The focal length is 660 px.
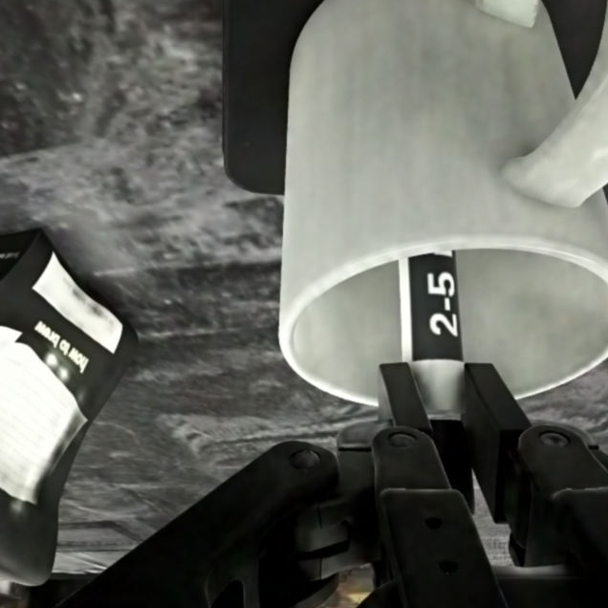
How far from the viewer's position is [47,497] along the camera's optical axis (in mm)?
338

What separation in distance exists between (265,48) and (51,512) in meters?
0.26

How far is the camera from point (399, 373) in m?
0.16

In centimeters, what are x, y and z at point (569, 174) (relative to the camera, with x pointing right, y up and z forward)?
(4.9, 2.4, 12.3)

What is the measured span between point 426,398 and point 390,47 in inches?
3.28

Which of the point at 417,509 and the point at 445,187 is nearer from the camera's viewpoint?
the point at 417,509

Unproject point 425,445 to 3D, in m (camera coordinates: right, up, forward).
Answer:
(0.022, -0.025, 0.118)

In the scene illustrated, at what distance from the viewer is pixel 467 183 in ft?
0.43

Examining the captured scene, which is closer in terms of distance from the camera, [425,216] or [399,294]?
[425,216]

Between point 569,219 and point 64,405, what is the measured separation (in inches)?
11.36

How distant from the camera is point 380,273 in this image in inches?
8.30

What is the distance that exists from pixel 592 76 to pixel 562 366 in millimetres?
84

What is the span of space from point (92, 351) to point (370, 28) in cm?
25.1

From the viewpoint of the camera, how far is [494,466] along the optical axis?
0.13 m

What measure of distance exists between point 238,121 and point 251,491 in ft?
0.50

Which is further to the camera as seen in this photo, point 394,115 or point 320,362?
point 320,362

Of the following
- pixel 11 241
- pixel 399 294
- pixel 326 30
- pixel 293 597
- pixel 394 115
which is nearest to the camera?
pixel 293 597

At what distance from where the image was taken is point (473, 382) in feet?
0.50

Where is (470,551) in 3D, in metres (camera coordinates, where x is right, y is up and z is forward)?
(0.021, -0.032, 0.085)

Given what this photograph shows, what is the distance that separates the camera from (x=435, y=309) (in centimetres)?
16.2

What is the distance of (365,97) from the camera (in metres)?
0.15

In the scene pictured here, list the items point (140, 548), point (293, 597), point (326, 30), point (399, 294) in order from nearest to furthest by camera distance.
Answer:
point (140, 548)
point (293, 597)
point (326, 30)
point (399, 294)

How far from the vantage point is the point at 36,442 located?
0.33m
